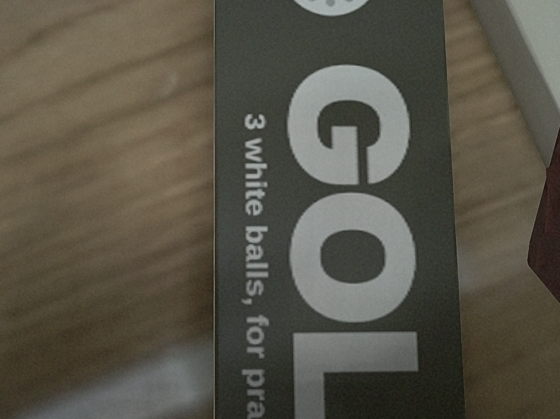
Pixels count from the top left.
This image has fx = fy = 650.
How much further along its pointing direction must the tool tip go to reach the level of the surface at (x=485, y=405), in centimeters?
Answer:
3.5
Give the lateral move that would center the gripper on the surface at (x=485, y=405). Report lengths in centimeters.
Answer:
6.2 to the right
